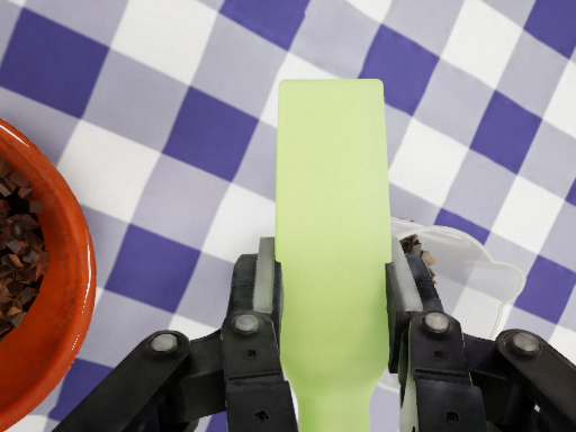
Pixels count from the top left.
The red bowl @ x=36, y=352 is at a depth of 26.1cm.
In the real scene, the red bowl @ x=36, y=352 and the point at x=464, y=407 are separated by 22.4cm, point to point.
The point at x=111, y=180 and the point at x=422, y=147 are 18.4cm apart.
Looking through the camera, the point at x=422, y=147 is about 33.6cm away.
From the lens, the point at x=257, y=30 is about 29.5cm away.
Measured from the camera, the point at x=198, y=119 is 29.5cm away.
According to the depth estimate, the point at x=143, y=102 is 28.6cm from the camera.
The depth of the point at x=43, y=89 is 27.1cm.
